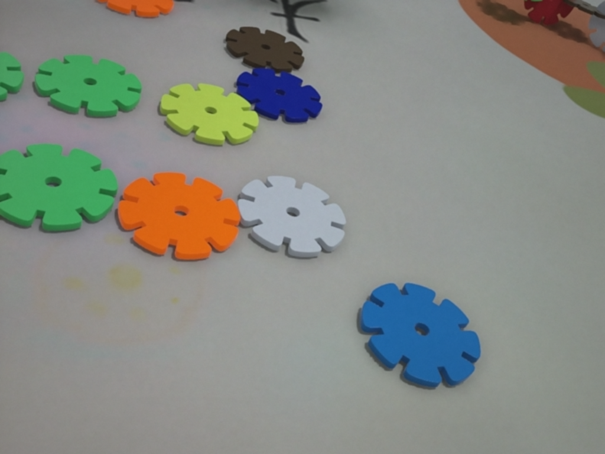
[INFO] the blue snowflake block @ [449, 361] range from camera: 16.5cm
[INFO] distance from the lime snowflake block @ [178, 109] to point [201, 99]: 1.1cm
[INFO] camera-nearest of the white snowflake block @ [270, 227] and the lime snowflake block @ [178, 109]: the white snowflake block
